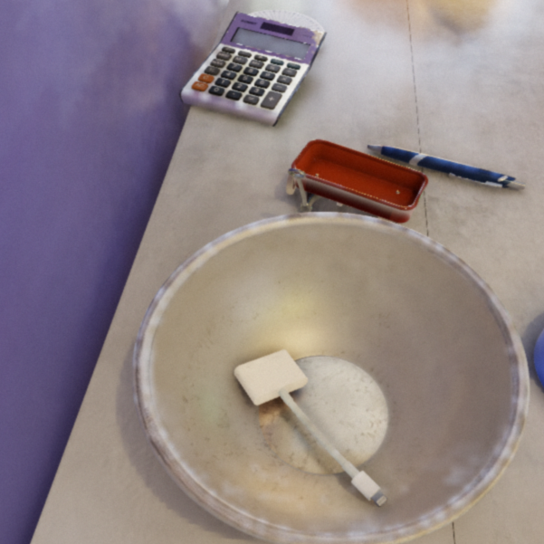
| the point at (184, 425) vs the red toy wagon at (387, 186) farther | red toy wagon at (387, 186) |
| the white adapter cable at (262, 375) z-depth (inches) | 12.7 |
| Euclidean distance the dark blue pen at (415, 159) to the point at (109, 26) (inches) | 10.3 |
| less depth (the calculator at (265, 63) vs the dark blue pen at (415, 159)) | dark blue pen |
